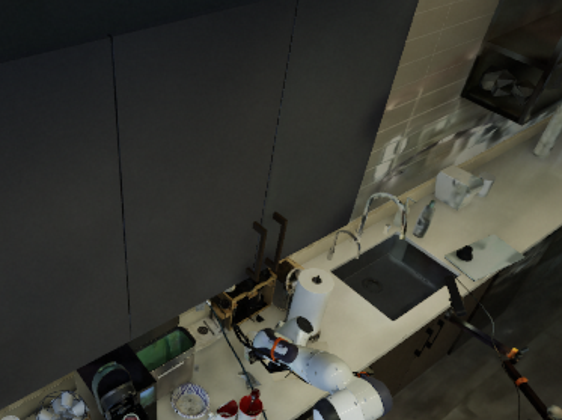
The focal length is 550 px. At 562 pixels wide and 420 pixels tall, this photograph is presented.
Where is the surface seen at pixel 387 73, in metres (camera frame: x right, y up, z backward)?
(0.293, 0.385, -1.701)

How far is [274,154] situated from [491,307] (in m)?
2.393

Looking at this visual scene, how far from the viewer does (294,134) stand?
154.2cm

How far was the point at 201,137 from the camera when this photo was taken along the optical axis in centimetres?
128.7

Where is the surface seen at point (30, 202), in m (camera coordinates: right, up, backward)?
(-0.495, 0.017, -1.033)

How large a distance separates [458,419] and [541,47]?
196.9 cm

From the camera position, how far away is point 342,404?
1.438 meters

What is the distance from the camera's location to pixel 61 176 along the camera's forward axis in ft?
3.464

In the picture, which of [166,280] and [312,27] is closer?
[312,27]

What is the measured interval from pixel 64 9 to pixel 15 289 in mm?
582

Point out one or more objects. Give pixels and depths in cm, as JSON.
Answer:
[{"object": "paper towel roll", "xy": [306, 306], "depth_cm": 222.8}]

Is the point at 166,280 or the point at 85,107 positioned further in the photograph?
the point at 166,280

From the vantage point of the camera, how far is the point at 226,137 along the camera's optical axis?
53.20 inches

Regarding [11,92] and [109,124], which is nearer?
[11,92]

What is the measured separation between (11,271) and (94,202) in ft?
0.752

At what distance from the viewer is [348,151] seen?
5.879 ft

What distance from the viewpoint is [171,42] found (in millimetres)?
1088

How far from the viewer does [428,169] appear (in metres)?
3.252
